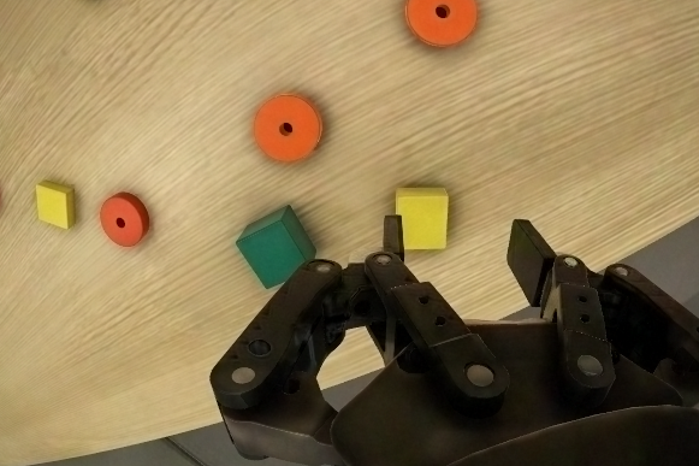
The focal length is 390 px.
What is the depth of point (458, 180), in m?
0.220
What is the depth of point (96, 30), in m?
0.169
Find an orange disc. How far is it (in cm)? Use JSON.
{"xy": [266, 131], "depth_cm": 19.6}
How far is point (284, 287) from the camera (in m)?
0.107
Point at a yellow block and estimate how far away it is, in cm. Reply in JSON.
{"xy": [410, 202], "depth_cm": 21.0}
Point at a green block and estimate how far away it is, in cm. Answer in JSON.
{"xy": [273, 260], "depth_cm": 21.6}
